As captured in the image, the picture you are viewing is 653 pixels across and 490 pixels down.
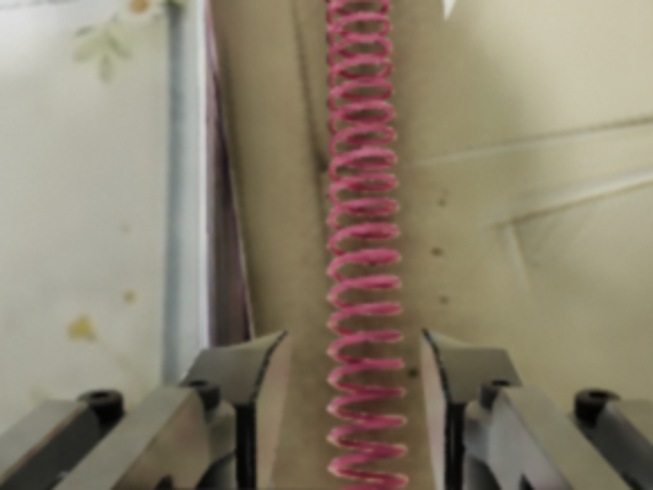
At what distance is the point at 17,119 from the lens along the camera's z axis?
213mm

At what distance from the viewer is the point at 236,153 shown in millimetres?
224

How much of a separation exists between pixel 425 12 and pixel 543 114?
1.66 inches

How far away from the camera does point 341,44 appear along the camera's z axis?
0.210 metres

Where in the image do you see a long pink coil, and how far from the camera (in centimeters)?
[368, 425], 18.2 centimeters

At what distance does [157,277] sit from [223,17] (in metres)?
0.080

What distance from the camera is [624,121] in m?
0.210

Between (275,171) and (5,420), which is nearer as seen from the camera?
(5,420)

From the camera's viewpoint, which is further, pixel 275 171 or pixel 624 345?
pixel 275 171

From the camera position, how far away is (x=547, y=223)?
0.206m

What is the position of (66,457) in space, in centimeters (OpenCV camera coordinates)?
(-3.0, 2.4, 10.7)

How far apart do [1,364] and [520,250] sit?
118 millimetres

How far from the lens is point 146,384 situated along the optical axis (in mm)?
191

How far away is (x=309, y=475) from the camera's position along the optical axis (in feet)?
0.652

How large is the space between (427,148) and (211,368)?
0.092 meters

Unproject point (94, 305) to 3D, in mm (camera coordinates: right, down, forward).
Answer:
(-51, 13, 198)

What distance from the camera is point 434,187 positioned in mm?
213
